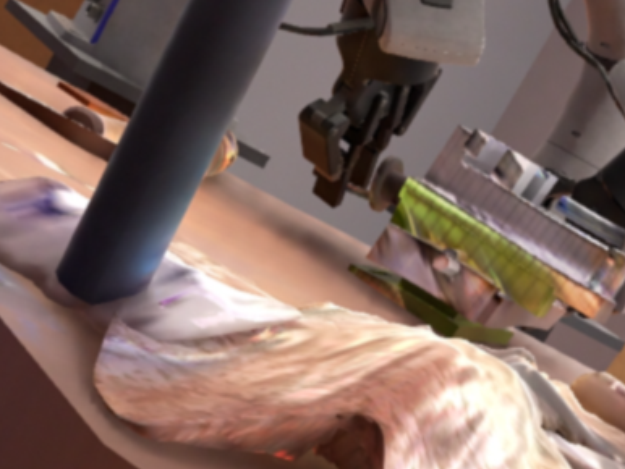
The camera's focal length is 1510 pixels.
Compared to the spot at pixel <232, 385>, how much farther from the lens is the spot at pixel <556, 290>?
Around 0.483 metres
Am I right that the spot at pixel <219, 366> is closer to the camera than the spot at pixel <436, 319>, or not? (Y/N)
Y
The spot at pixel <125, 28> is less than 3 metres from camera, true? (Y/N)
Y
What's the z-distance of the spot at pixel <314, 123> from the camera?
Around 1.008 metres
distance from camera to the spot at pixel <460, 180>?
Around 1.010 metres
